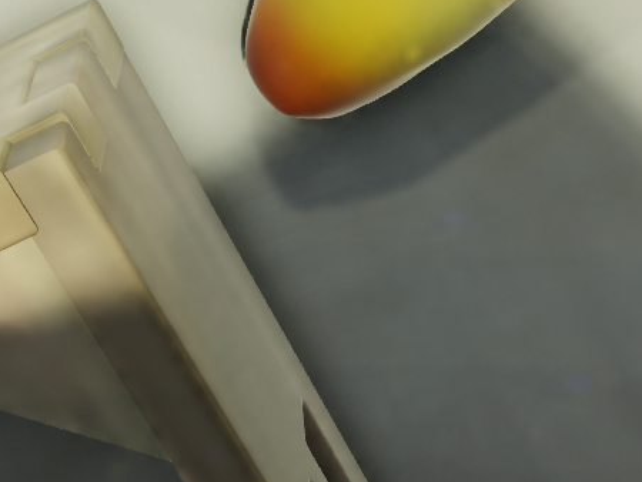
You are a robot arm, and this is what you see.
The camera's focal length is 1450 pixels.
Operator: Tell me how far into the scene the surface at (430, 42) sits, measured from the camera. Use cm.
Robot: 17.8 centimetres.
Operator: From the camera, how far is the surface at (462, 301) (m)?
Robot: 0.227 metres.
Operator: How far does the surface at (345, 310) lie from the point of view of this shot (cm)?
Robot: 22.6 centimetres.
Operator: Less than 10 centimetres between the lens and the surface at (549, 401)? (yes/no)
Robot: No.
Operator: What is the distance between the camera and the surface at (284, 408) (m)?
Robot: 0.203 metres.
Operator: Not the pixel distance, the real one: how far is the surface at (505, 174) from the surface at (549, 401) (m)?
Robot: 0.042 metres.
